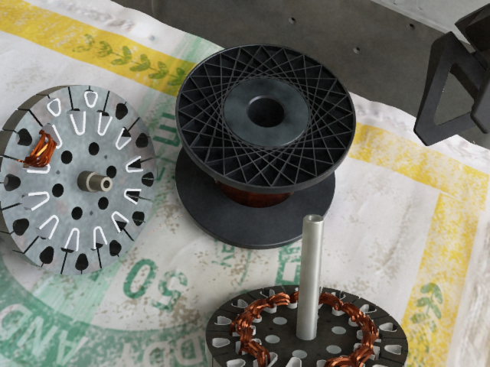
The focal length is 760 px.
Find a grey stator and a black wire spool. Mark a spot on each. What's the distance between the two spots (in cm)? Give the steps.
Grey stator: pixel (90, 154), depth ≈ 49.9 cm
Black wire spool: pixel (259, 192), depth ≈ 47.9 cm
Difference across the image ≈ 11.3 cm
Depth difference = 49.9 - 47.9 = 2.0 cm
Straight-line distance = √(difference across the image² + depth difference²) = √(11.3² + 2.0²) = 11.5 cm
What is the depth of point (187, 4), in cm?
91.3
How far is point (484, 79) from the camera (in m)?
0.436
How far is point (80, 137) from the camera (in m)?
0.492
